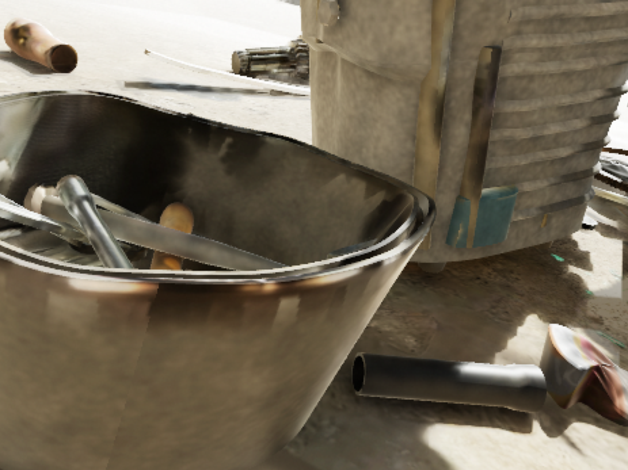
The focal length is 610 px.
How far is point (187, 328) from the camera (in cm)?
27.6
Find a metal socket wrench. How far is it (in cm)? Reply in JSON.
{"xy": [90, 224], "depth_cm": 44.4}
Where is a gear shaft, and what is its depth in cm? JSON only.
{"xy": [277, 61], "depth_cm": 144.3}
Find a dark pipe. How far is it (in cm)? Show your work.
Position in the image: (396, 378)
Edge pixels: (351, 375), (546, 389)
Size in the image = √((546 - 351)² + (389 - 375)²) = 196 px
Real size ≈ 14.1 cm
Depth = focal length · real size / size in the image = 610 · 14.1 / 196 = 43.9 cm
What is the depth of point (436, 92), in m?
0.509
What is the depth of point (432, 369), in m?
0.439
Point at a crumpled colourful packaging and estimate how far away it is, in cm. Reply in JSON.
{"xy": [612, 397], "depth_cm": 46.3}
